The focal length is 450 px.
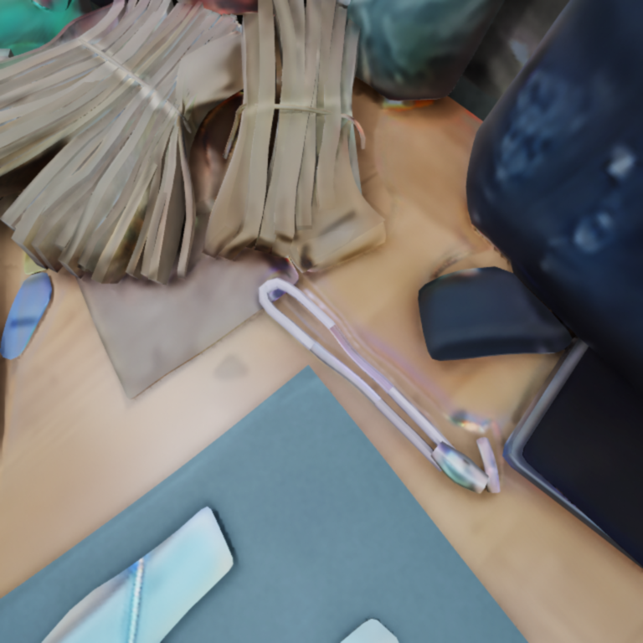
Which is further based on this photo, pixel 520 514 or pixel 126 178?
pixel 126 178

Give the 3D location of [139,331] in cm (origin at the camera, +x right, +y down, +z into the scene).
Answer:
(-8.9, 0.5, 22.2)

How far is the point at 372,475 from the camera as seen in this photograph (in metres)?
0.194

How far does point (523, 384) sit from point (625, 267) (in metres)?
0.066

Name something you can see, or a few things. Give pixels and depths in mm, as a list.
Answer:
- small black block [486,329]: 204 mm
- light blue template [154,613]: 173 mm

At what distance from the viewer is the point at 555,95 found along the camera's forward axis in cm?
19.0

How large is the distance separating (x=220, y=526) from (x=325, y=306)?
11.0cm

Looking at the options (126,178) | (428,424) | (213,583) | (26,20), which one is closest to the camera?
(213,583)

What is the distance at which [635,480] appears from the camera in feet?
0.585

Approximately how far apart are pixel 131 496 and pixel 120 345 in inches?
2.75

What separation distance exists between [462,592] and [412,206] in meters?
0.185

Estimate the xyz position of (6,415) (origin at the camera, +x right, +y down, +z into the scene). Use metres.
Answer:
(-0.146, 0.044, 0.209)

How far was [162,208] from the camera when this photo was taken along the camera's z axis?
0.710ft

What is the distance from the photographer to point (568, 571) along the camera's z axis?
0.182 meters

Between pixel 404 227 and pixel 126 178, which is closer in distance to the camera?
pixel 126 178

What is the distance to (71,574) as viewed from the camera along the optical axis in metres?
0.181

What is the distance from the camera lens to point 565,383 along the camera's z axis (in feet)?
0.650

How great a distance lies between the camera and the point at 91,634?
17.1cm
